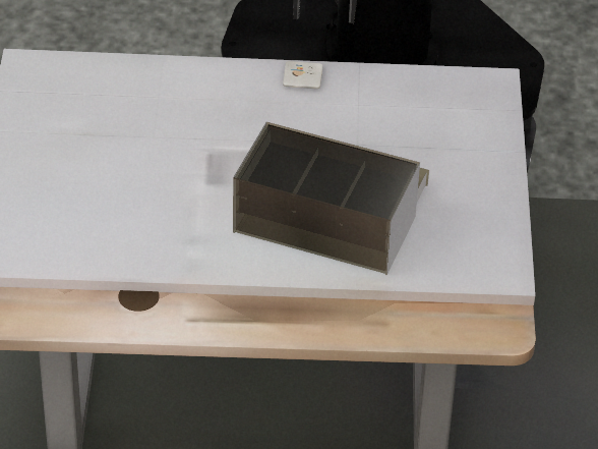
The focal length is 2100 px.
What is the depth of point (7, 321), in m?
2.820
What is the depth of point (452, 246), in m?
2.944
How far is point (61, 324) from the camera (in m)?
2.822
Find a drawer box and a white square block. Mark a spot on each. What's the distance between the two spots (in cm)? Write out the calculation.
Drawer box: pixel (297, 174), depth: about 288.4 cm
White square block: pixel (299, 75), depth: about 318.7 cm
Difference in the image plane: about 16.0 cm
Depth difference = 318.7 - 288.4 = 30.3 cm
Total distance = sqrt(difference in the image plane^2 + depth difference^2) = sqrt(16.0^2 + 30.3^2) = 34.3 cm
